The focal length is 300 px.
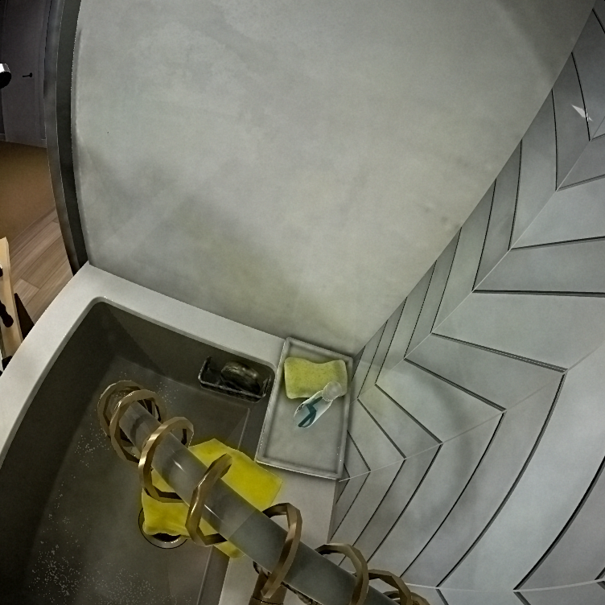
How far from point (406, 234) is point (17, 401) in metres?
0.68

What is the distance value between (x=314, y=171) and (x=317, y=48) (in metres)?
0.15

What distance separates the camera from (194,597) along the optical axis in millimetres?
362

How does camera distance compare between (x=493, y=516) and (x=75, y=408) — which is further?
(x=75, y=408)

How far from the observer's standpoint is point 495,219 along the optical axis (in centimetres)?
28.6

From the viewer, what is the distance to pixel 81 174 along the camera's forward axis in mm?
379

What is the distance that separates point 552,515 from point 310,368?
452 mm

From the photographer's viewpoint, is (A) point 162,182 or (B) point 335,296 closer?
(A) point 162,182

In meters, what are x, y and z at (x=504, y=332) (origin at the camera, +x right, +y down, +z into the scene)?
(0.188, 0.028, 0.229)

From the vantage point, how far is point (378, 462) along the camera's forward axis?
0.35 m

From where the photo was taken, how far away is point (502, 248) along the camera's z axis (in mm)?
263

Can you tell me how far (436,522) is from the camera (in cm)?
20.3

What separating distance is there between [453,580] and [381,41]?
0.51m

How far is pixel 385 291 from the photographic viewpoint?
46.3cm

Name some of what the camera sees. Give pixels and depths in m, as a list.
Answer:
- sink caddy [213,382]: 0.590 m
- small soap bottle [310,409]: 0.442 m
- faucet [141,395]: 0.086 m

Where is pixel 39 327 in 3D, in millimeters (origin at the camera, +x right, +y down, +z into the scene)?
(-508, 48, 408)

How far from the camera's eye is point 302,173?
349mm

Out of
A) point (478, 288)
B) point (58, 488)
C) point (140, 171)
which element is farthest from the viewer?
point (58, 488)
